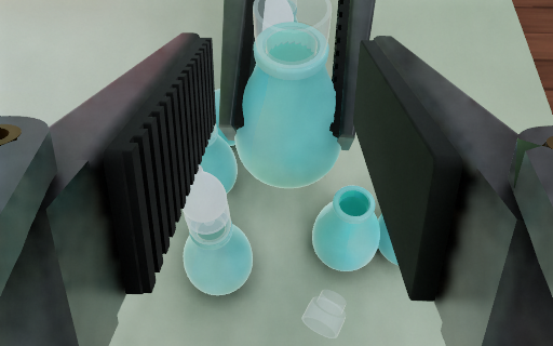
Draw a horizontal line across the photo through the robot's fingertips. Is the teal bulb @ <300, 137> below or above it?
below
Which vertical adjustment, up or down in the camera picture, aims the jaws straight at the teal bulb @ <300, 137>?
down
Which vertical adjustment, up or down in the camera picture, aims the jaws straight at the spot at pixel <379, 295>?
down
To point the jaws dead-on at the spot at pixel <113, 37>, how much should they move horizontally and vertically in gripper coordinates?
left: 13.6 centimetres; down: 4.5 centimetres
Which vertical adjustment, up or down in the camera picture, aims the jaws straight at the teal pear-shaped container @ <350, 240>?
down
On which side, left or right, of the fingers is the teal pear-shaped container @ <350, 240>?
right
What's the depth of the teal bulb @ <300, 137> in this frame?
around 14.1 centimetres
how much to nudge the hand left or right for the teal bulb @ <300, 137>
right: 0.5 centimetres
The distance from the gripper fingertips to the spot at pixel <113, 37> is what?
around 30.7 centimetres
